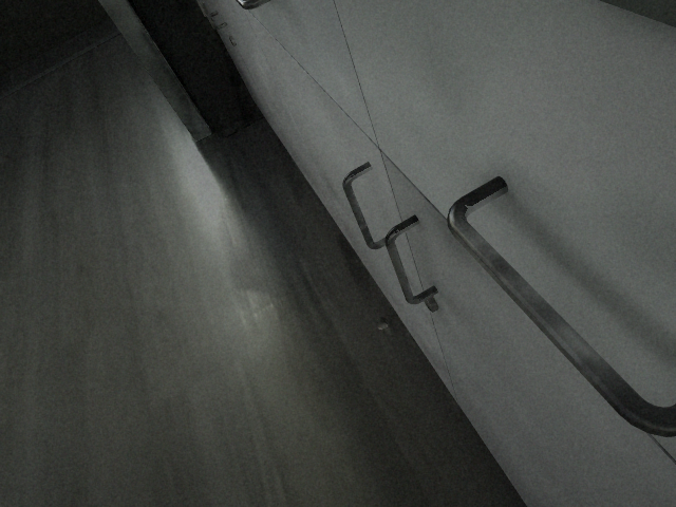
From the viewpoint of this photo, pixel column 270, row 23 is 19.2 inches away.
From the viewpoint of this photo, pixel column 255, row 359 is 41.7 inches away.
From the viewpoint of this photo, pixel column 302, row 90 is 20.7 inches away.
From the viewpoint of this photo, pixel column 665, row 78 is 3.8 inches away.
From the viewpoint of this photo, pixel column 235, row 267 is 49.3 inches away.
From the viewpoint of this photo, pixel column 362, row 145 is 15.4 inches away.
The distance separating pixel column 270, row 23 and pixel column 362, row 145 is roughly 7.8 inches.
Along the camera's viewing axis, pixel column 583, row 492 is 13.1 inches out.
